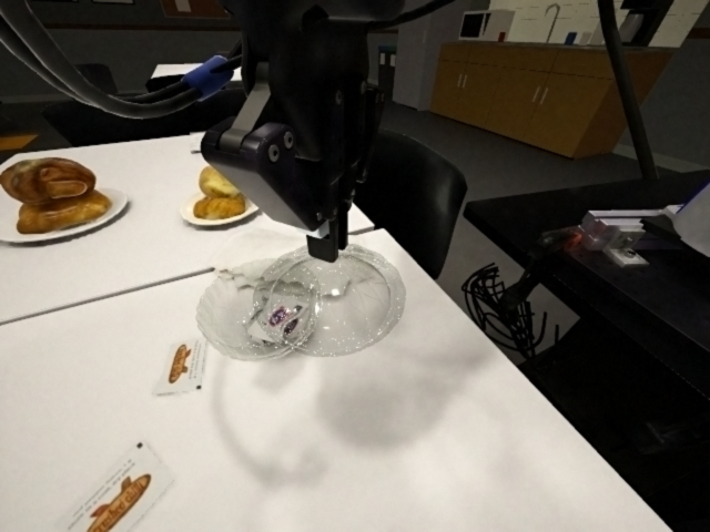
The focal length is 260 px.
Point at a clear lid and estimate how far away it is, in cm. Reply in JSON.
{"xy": [317, 304], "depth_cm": 18.7}
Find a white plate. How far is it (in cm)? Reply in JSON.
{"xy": [9, 217], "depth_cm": 46.5}
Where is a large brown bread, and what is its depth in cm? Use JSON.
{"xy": [26, 188], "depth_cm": 41.0}
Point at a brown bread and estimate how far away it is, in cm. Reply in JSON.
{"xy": [47, 214], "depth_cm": 43.6}
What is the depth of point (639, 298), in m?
0.32
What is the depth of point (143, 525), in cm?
18.6
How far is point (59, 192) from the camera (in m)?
0.43
